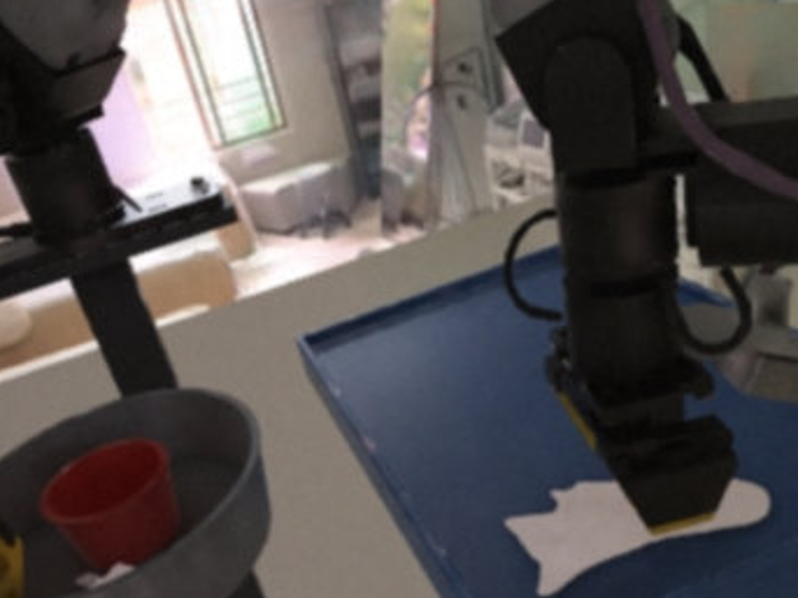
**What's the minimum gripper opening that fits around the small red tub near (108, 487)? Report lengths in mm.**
approximately 67 mm

